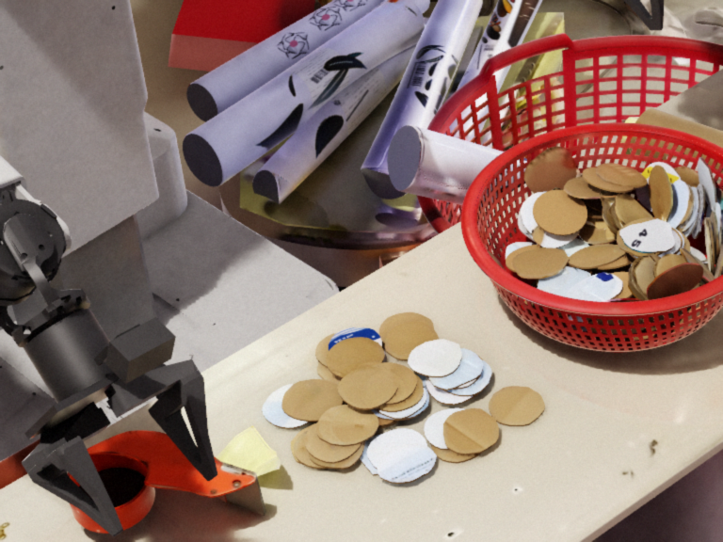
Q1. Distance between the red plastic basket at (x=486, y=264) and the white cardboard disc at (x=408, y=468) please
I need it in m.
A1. It's about 0.2 m.

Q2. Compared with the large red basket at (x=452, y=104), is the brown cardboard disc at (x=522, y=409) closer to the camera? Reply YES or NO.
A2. YES

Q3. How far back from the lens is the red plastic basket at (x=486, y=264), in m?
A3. Estimated at 1.7 m.

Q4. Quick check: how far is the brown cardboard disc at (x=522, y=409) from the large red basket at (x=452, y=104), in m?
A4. 0.6 m

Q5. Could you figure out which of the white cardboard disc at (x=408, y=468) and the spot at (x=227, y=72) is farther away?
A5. The spot at (x=227, y=72), I'd say.

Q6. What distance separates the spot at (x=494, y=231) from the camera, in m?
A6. Close to 1.8 m.

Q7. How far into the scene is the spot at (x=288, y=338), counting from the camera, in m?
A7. Maybe 1.7 m.

